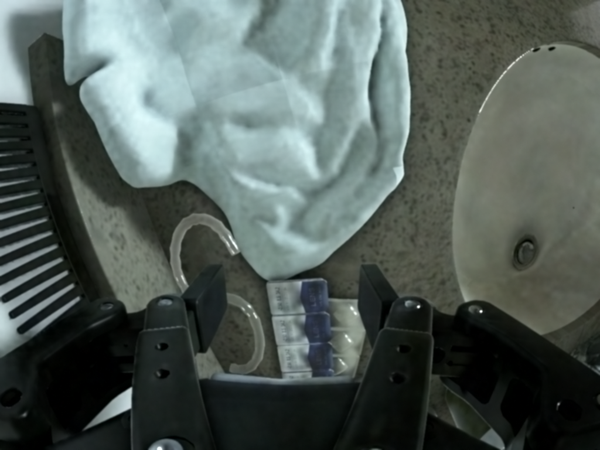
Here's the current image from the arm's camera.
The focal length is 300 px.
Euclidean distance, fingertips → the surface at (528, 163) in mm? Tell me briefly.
My estimate: 425 mm.
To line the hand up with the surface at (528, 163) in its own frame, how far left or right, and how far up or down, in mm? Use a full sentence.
It's 345 mm to the right and 68 mm up in the gripper's frame.
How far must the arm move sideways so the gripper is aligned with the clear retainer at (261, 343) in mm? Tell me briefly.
Maybe 29 mm to the left.
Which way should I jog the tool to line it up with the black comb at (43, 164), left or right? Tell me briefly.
Hmm, left.
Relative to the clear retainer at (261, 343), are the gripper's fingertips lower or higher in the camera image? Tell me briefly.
The gripper's fingertips are higher in the camera image.
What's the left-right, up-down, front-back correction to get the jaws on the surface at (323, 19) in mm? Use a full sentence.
Travel 17 mm to the right, 135 mm up and 39 mm forward.
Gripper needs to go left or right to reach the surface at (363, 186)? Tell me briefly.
Right, I think.
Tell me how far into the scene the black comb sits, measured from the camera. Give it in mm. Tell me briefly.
The depth is 125 mm.
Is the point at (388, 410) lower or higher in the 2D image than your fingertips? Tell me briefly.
In the 2D image, the point at (388, 410) appears lower than the fingertips.
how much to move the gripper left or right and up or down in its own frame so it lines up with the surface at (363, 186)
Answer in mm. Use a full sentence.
The gripper should go 45 mm to the right and 36 mm up.
